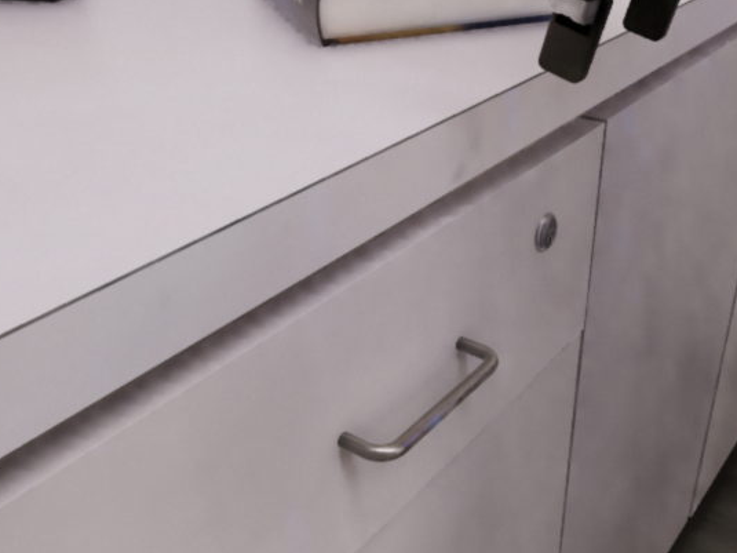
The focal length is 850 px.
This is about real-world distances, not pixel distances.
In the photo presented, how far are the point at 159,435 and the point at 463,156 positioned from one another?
20.6 centimetres

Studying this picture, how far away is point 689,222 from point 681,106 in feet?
0.477

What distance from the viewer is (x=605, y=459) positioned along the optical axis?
0.767m

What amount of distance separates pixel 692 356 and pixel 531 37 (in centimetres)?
52.6

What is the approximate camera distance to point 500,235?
47.4 centimetres

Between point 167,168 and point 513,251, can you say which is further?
point 513,251

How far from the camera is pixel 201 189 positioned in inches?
13.22

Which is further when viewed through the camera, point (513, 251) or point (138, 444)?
point (513, 251)

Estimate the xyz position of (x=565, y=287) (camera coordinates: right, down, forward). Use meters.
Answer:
(0.134, 0.007, 0.572)

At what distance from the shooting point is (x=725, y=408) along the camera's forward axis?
116.1cm

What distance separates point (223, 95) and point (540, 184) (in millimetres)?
187

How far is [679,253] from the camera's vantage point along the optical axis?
2.526 feet

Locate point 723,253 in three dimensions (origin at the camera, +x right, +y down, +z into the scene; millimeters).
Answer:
(385, -25, 906)

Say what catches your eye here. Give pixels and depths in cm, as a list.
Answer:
- drawer (57, 548): 28.1 cm

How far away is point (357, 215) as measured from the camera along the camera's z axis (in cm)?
36.6

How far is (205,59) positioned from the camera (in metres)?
0.512

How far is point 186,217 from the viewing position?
31.3cm

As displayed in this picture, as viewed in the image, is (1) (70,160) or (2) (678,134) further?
(2) (678,134)
